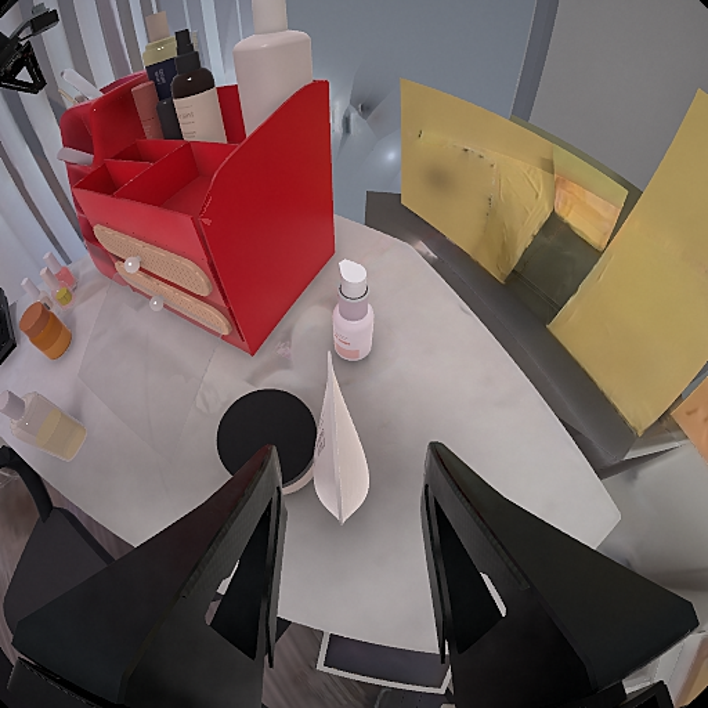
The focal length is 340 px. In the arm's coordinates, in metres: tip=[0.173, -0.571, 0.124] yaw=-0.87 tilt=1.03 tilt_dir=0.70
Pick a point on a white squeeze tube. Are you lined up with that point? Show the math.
White squeeze tube: at (332, 465)
Spot straight below the gripper: (350, 489)
Gap right in the image ~ -0.006 m
Gap up in the image ~ 0.008 m
Image right, in the arm's axes = (cos(yaw), sin(yaw)) = (cos(-0.87), sin(-0.87)) = (0.645, -0.764)
Image up, in the arm's axes = (-sin(yaw), cos(yaw)) = (0.764, 0.645)
Move = gap right * image right + gap up * image up = -0.006 * (0.645, -0.764) + 0.008 * (0.764, 0.645) = (0.002, 0.010) m
Target = tip + move = (0.173, -0.571) + (0.002, 0.010) = (0.175, -0.561) m
Distance to move = sqrt(0.002**2 + 0.010**2) = 0.010 m
Lined up (within 0.02 m)? 0.010 < 0.02, so yes
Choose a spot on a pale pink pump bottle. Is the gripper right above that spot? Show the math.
Pale pink pump bottle: at (349, 317)
Spot straight below the gripper: (350, 489)
Gap right in the image ~ 0.002 m
Gap up in the image ~ 0.151 m
Image right, in the arm's axes = (cos(yaw), sin(yaw)) = (cos(-0.87), sin(-0.87)) = (0.645, -0.764)
Image up, in the arm's axes = (-sin(yaw), cos(yaw)) = (0.764, 0.645)
Move = gap right * image right + gap up * image up = 0.002 * (0.645, -0.764) + 0.151 * (0.764, 0.645) = (0.117, 0.096) m
Target = tip + move = (0.173, -0.571) + (0.117, 0.096) = (0.290, -0.475) m
Distance to move = sqrt(0.117**2 + 0.096**2) = 0.151 m
Lined up (within 0.02 m)? 0.151 >= 0.02, so no
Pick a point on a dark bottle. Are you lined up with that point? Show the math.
Dark bottle: at (201, 85)
Spot straight below the gripper: (350, 489)
Gap right in the image ~ -0.127 m
Gap up in the image ~ 0.296 m
Image right, in the arm's axes = (cos(yaw), sin(yaw)) = (cos(-0.87), sin(-0.87)) = (0.645, -0.764)
Image up, in the arm's axes = (-sin(yaw), cos(yaw)) = (0.764, 0.645)
Move = gap right * image right + gap up * image up = -0.127 * (0.645, -0.764) + 0.296 * (0.764, 0.645) = (0.144, 0.288) m
Target = tip + move = (0.173, -0.571) + (0.144, 0.288) = (0.317, -0.283) m
Distance to move = sqrt(0.144**2 + 0.288**2) = 0.322 m
Lined up (within 0.02 m)? 0.322 >= 0.02, so no
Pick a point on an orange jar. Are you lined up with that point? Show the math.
Orange jar: at (56, 331)
Spot straight below the gripper: (350, 489)
Gap right in the image ~ -0.373 m
Gap up in the image ~ 0.175 m
Image right, in the arm's axes = (cos(yaw), sin(yaw)) = (cos(-0.87), sin(-0.87)) = (0.645, -0.764)
Image up, in the arm's axes = (-sin(yaw), cos(yaw)) = (0.764, 0.645)
Move = gap right * image right + gap up * image up = -0.373 * (0.645, -0.764) + 0.175 * (0.764, 0.645) = (-0.107, 0.398) m
Target = tip + move = (0.173, -0.571) + (-0.107, 0.398) = (0.066, -0.173) m
Distance to move = sqrt((-0.107)**2 + 0.398**2) = 0.412 m
Lined up (within 0.02 m)? 0.412 >= 0.02, so no
